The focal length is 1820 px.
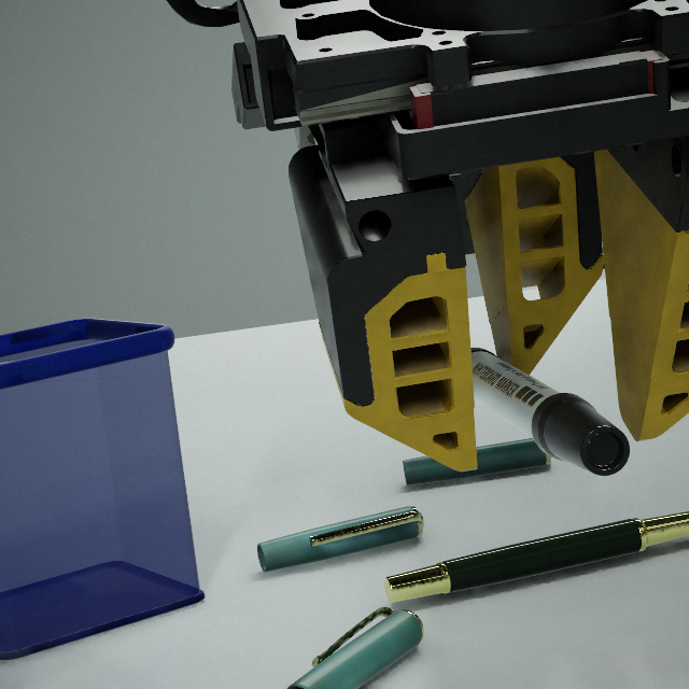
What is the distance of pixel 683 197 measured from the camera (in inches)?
12.86

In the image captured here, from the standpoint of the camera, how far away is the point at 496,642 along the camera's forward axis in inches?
21.82

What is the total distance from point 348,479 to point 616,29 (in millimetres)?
502

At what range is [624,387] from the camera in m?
0.383

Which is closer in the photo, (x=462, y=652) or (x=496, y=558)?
(x=462, y=652)

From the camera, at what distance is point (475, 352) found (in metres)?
0.475

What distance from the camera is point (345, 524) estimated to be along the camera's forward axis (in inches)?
26.67

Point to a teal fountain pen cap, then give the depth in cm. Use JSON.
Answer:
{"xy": [406, 525], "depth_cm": 68.1}

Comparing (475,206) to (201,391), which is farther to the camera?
(201,391)

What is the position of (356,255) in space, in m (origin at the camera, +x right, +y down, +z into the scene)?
(0.002, -0.016, 0.326)

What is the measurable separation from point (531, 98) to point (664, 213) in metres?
0.041

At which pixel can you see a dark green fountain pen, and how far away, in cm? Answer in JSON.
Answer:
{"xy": [504, 564], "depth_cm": 60.9}

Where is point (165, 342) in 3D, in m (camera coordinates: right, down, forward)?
(-0.062, -0.001, 0.628)

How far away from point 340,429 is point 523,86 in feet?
2.015

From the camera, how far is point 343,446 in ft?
2.875

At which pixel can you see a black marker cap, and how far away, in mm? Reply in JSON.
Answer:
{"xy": [565, 431], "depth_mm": 360}

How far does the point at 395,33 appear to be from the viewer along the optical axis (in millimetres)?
326

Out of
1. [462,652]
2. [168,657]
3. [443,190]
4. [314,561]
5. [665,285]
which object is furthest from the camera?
[314,561]

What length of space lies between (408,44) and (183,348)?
99.3cm

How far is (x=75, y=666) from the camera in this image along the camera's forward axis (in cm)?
59.1
